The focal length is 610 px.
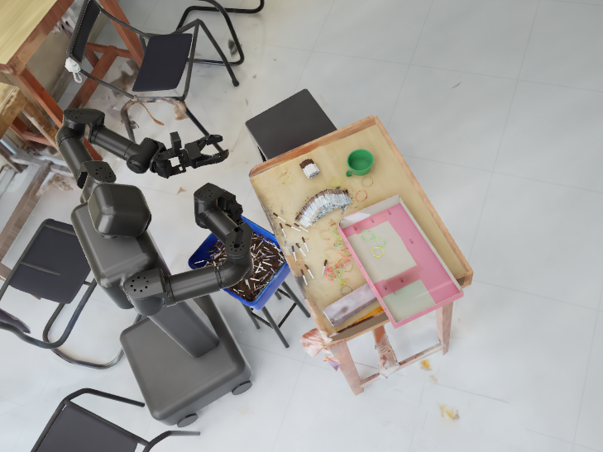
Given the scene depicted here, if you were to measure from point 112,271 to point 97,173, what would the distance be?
377mm

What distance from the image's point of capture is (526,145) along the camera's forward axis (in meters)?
3.120

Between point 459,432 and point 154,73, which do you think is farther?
point 154,73

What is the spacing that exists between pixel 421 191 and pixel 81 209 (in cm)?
113.6

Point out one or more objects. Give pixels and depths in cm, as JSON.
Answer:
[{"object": "black chair", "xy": [50, 264], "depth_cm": 283.7}, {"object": "pink tray", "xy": [394, 280], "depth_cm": 201.5}]

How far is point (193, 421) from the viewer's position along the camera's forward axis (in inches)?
109.08

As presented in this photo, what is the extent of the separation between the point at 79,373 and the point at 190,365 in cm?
71.2

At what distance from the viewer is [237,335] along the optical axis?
2.952 m

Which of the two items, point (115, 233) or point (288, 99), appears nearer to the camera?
point (115, 233)

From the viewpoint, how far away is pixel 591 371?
2.557 meters

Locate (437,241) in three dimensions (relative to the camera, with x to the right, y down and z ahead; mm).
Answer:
(468, 54, 2104)

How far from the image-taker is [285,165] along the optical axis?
2.360 m

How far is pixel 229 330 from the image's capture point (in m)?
2.797

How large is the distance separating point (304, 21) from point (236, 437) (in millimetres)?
2492

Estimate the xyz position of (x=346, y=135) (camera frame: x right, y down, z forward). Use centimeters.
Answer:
(17.5, -34.8, 237.7)

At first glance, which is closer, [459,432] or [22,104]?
[459,432]

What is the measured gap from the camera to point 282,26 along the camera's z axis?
152.30 inches

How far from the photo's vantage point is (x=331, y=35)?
3.750 m
